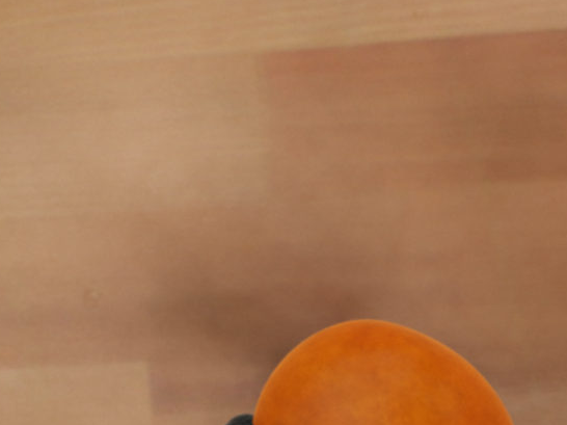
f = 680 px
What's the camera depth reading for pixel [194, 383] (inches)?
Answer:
7.9 inches
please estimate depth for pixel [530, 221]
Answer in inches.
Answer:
8.1 inches
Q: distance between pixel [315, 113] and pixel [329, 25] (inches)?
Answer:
1.0 inches
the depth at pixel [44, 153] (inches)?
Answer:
7.7 inches
